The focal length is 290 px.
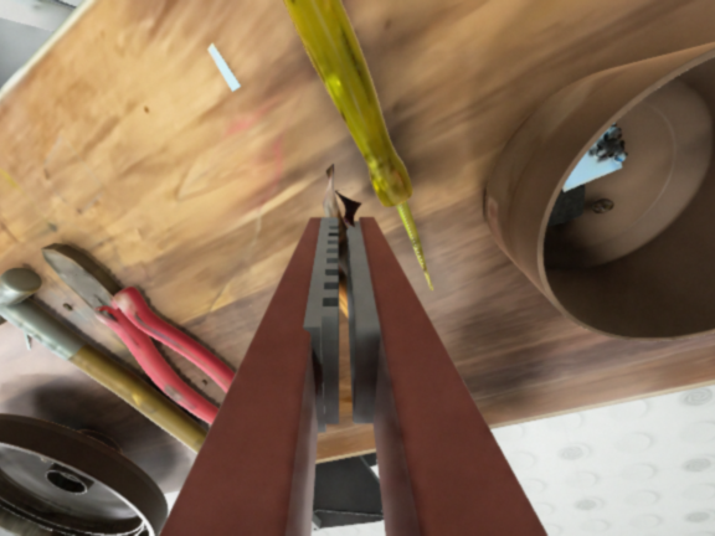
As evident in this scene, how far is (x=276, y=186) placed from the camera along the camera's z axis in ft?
0.520

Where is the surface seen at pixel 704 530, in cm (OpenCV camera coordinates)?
(125.5, 95.8, 111.7)

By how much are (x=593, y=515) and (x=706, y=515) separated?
0.346 metres

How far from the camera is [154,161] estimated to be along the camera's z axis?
0.509ft

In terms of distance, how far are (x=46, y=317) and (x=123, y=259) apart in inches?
3.48

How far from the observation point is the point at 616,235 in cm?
15.9

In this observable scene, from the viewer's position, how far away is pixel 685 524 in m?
1.107

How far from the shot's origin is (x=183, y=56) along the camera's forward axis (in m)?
0.132

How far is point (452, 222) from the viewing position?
0.163m

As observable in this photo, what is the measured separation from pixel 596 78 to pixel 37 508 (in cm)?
56.5

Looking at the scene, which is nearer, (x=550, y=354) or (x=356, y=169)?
(x=356, y=169)

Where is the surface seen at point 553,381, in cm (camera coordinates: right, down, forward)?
(13.8, 8.1, 21.2)

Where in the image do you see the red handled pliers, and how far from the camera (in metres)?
(107, 300), 0.187 metres

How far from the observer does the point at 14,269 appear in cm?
18.3

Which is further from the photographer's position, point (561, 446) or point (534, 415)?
point (561, 446)

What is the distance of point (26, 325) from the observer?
0.194 m

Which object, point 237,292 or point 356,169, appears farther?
point 237,292

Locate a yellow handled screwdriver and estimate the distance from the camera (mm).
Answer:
(345, 71), 116 mm

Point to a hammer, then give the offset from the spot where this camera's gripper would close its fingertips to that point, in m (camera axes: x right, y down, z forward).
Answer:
(10, 292), offset (-0.230, 0.020, 0.106)

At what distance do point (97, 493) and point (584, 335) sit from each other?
18.81 inches
